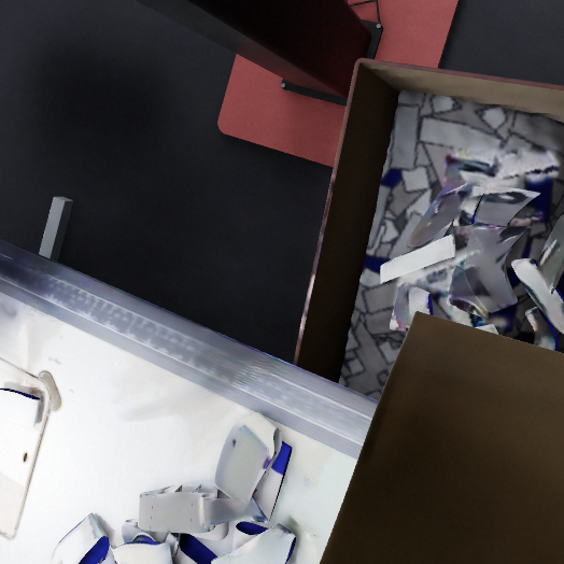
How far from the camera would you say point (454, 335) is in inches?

18.4 in

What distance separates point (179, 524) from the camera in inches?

24.6 in

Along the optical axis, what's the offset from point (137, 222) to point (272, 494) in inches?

-35.3 in

